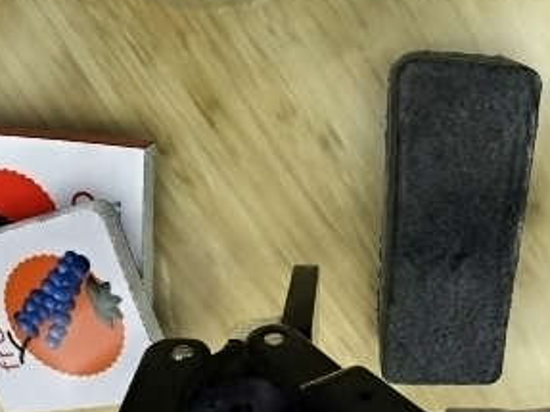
| closest to lens, the spot at pixel 453,156 or the white book at 58,299 | The spot at pixel 453,156. |
| camera depth of the spot at pixel 206,236 | 0.23 m. |
| the white book at 58,299 ↔ the black block at 451,322 distance | 0.16 m. |
| range the spot at pixel 453,156 to the spot at pixel 462,221 | 0.02 m. |
| nearest to cam (the spot at pixel 483,163|the spot at pixel 370,184) | The spot at pixel 483,163. |
| less depth (the spot at pixel 133,322 vs the spot at pixel 462,221) | The spot at pixel 462,221. |
| measured depth of the black block at 451,322 | 0.20 m. |
